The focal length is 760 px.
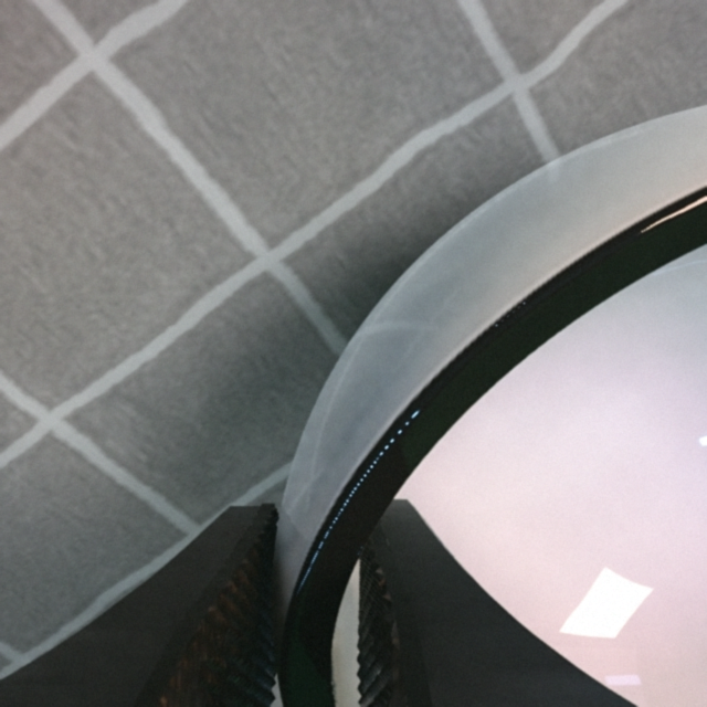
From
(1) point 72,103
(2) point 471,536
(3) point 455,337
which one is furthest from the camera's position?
(2) point 471,536

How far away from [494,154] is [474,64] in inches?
0.58

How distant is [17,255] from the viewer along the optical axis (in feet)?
0.38

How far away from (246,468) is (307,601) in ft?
0.24

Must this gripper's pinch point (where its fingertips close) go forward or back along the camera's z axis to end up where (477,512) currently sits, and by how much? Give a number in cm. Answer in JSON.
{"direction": "forward", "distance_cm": 3.4}

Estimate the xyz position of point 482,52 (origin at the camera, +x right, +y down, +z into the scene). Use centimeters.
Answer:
(1.9, -4.5, 11.3)

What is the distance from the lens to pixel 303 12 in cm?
10.5

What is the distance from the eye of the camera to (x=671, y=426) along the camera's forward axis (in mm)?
134

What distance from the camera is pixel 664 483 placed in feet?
0.45

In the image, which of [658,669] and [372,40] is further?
[658,669]

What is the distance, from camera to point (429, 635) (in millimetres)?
57

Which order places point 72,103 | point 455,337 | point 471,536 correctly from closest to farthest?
1. point 455,337
2. point 72,103
3. point 471,536

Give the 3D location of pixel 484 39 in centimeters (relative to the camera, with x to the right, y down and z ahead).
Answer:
(1.9, -4.7, 11.2)

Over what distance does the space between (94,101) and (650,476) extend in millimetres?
112

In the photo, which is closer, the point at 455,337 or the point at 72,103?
the point at 455,337

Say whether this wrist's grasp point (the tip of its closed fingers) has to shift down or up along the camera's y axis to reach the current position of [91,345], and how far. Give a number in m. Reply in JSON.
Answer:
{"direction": "up", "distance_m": 0.031}

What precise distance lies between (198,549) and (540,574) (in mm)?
80

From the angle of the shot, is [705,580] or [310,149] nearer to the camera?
[310,149]

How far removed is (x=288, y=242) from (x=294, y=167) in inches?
0.49

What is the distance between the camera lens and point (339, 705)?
0.09 metres

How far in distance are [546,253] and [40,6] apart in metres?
0.08

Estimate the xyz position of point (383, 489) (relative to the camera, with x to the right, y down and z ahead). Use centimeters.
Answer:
(0.3, 1.2, 6.8)

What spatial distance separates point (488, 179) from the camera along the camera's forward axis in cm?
12.5

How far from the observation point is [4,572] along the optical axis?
0.15 metres

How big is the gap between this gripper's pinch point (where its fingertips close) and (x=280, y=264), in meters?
0.05

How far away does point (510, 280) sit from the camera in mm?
62

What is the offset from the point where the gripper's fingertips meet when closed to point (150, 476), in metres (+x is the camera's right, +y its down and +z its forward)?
(-0.033, -0.007, 0.045)
